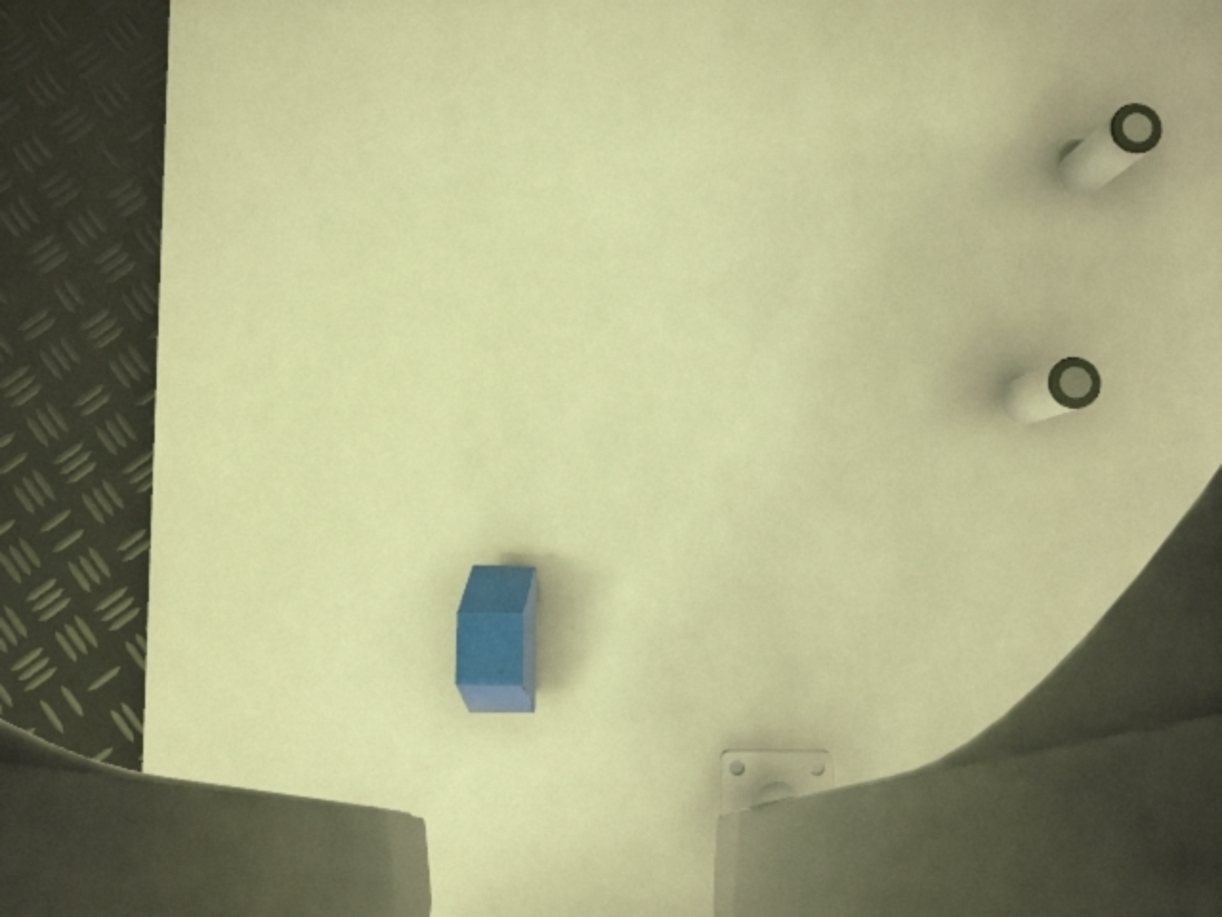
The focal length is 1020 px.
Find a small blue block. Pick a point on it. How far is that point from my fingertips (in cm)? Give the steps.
Where the fingertips would meet: at (572, 856), depth ≈ 10.3 cm
Small blue block: at (495, 633), depth ≈ 13.8 cm
Ahead = object depth − fingertip depth = 13.8 − 10.3 = 3.5 cm
Right of the fingertips ≈ -1.2 cm
Down from the fingertips ≈ -1.7 cm
Total distance = √(ahead² + right² + down²) = √(3.5² + (-1.2)² + (-1.7)²) = 4.1 cm
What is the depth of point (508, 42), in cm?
17.3
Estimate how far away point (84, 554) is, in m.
0.17
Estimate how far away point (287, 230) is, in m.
0.17
